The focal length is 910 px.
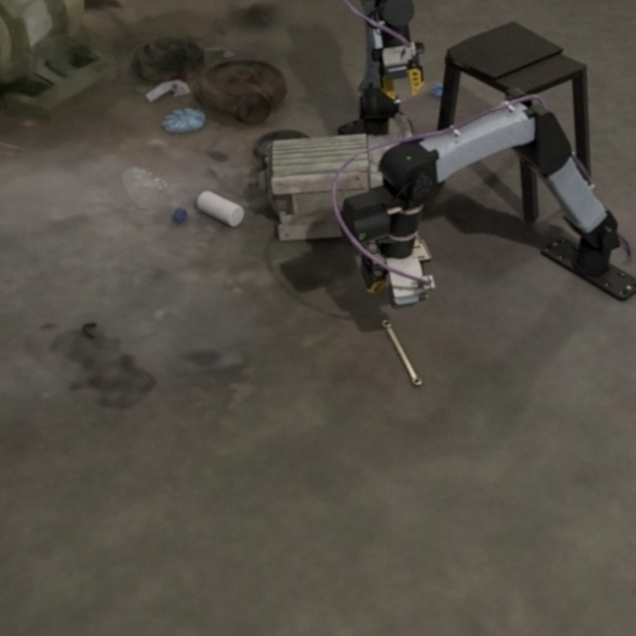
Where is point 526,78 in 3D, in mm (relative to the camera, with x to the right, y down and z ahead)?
(391, -449, 1694)

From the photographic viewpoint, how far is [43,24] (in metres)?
2.322

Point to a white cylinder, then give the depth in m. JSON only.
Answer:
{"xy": [230, 217], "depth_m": 1.830}

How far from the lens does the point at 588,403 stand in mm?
1472

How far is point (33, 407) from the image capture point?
1480 millimetres

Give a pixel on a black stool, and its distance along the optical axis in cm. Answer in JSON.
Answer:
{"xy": [509, 51], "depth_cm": 176.8}

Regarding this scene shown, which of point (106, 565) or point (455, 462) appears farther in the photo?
point (455, 462)

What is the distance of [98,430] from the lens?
4.729 ft

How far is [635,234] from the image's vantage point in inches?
71.82

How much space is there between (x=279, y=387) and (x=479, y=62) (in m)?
0.741

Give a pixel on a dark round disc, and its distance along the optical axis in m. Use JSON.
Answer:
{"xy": [158, 68], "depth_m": 2.316}

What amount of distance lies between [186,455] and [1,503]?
0.882 feet

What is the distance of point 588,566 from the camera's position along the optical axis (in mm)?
1242

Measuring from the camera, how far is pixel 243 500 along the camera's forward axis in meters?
1.335

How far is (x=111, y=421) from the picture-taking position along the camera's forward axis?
1455 mm

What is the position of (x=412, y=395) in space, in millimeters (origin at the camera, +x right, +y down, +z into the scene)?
(154, 126, 1490)

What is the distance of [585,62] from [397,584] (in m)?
1.708

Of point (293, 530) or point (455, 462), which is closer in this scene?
point (293, 530)

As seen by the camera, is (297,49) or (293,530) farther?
(297,49)

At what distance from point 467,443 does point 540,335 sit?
0.294 meters

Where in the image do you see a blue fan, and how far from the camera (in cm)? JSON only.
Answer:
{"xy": [195, 119], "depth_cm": 217.9}
